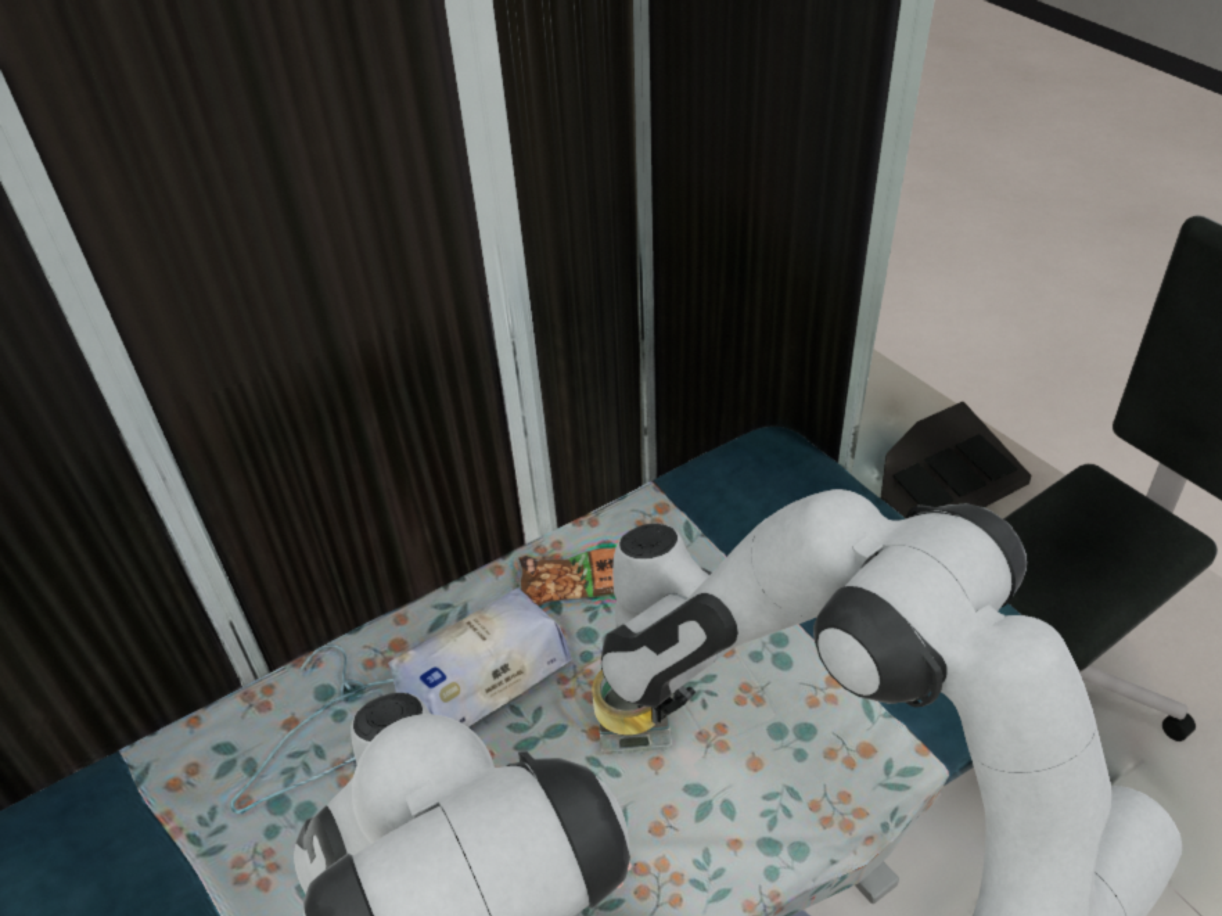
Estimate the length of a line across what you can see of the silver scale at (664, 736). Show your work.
Actual size ≈ 9.8 cm
Opposite edges: (599, 739), (670, 732)
Size in pixels = √((670 − 599)² + (739 − 732)²) = 71 px
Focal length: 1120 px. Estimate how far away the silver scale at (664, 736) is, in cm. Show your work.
Distance from the camera = focal length × actual size ÷ size in pixels = 1120 × 9.8 ÷ 71 = 154.6 cm
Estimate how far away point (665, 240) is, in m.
2.075
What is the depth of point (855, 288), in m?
1.761
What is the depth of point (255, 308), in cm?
149.7
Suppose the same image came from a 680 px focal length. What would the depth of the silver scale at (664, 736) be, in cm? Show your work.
Distance from the camera = focal length × actual size ÷ size in pixels = 680 × 9.8 ÷ 71 = 93.9 cm
